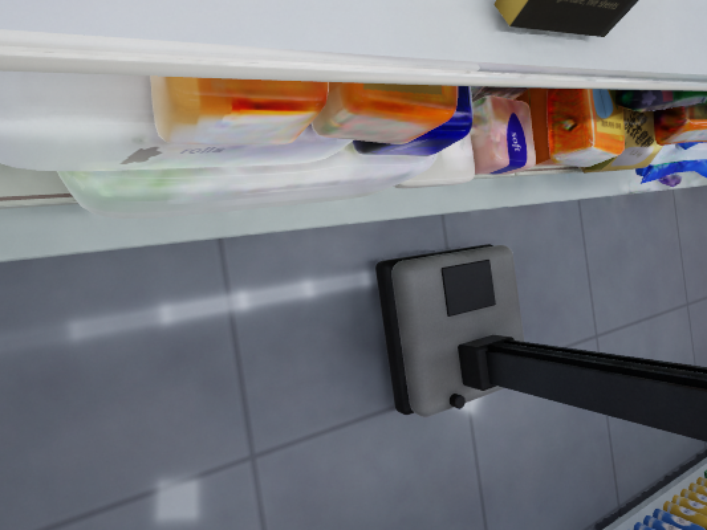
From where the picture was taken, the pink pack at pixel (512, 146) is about 0.877 m away.
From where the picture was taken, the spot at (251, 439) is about 1.190 m away.
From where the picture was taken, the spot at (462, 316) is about 1.321 m away.
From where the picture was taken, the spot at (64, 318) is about 0.990 m away.
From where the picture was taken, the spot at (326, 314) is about 1.320 m away.
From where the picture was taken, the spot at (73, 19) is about 0.145 m away.
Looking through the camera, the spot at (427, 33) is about 0.222 m away.
